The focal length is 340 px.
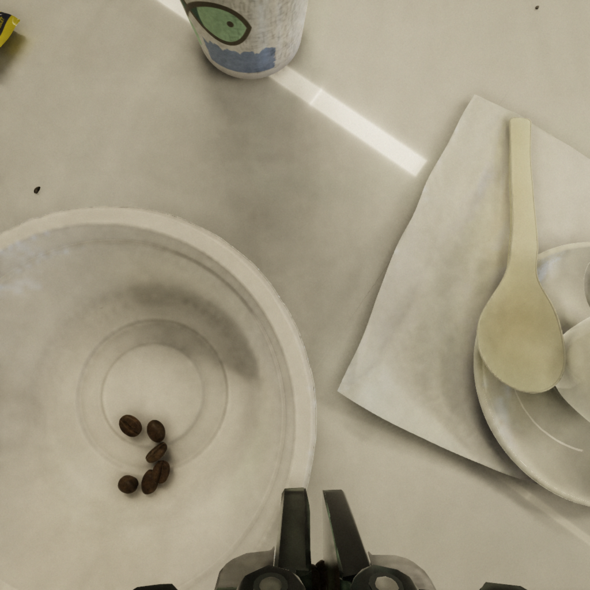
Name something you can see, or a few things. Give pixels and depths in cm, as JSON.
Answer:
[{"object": "pale utensil", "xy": [534, 358], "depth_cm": 15.1}, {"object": "coffee bean", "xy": [128, 427], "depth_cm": 16.4}]

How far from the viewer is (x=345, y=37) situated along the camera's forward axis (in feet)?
0.642

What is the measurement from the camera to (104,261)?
146mm

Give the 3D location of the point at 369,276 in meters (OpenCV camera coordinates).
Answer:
(0.039, -0.010, 0.181)

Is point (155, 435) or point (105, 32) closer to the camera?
point (155, 435)

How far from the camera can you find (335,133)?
189 millimetres

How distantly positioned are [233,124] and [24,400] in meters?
0.173

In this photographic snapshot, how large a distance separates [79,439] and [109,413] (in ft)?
0.061

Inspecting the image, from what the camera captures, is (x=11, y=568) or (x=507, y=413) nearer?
(x=11, y=568)

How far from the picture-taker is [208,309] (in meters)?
0.172

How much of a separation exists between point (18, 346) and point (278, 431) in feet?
0.405

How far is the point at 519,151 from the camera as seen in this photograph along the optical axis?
17.9 centimetres

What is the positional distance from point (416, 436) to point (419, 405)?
0.065 feet

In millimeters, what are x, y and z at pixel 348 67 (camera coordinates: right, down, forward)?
(30, -128, 194)

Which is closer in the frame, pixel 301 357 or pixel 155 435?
pixel 301 357

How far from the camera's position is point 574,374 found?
137 millimetres

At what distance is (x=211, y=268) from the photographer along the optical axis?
0.132 meters

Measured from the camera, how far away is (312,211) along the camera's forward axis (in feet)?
0.604
